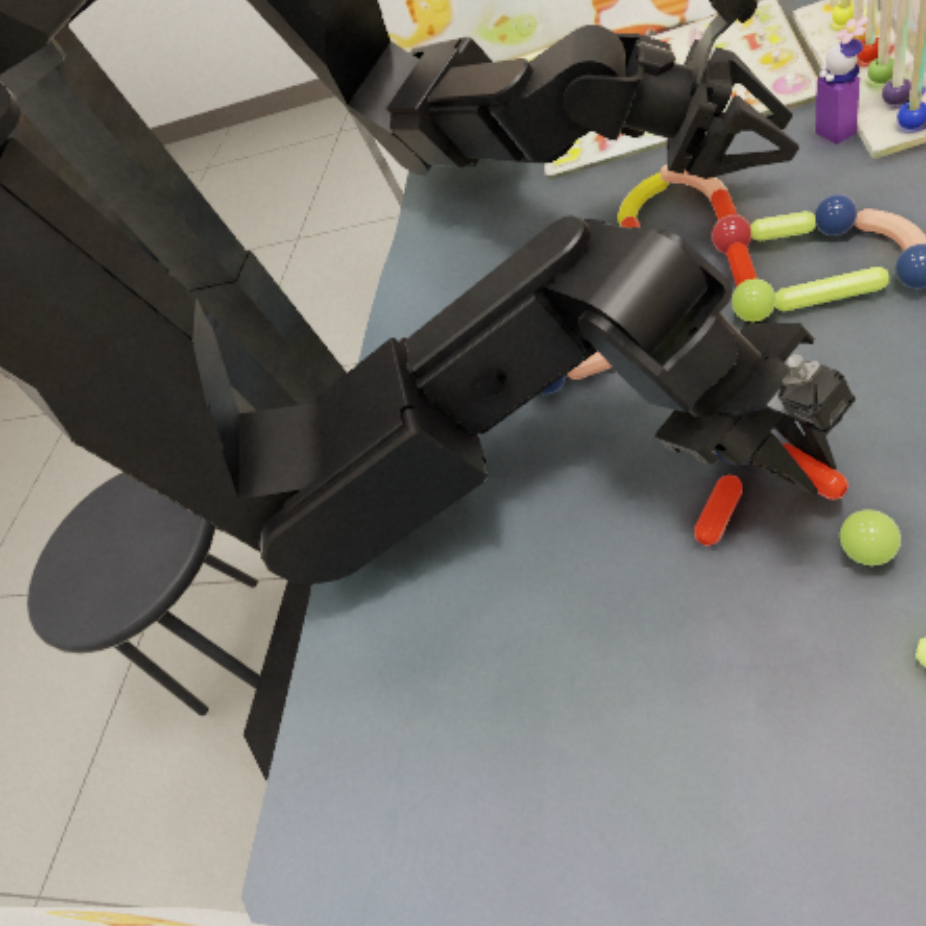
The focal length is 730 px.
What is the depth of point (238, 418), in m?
0.536
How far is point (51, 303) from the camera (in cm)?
35.7
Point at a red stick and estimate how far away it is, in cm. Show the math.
Position in the image: (722, 497)
Endpoints: (701, 543), (736, 475)
Size in the image = √((736 - 701)² + (543 - 475)²) = 76 px
Physical size ≈ 5.5 cm
Depth = focal length · physical size / size in the image = 730 · 5.5 / 76 = 52.8 cm
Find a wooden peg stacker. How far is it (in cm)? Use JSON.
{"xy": [810, 21], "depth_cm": 84.2}
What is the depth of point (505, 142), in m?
0.654
